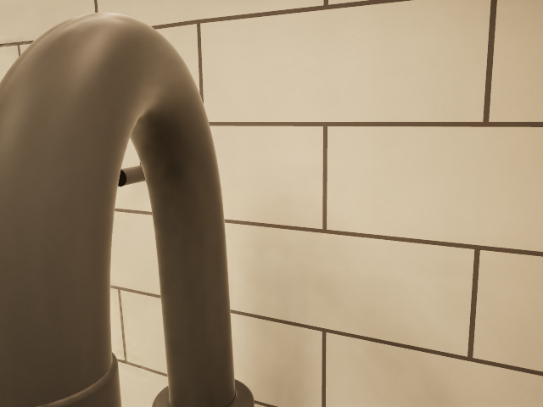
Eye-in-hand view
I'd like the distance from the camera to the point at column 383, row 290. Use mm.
174
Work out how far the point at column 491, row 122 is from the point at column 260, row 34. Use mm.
81
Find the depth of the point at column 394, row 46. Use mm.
158
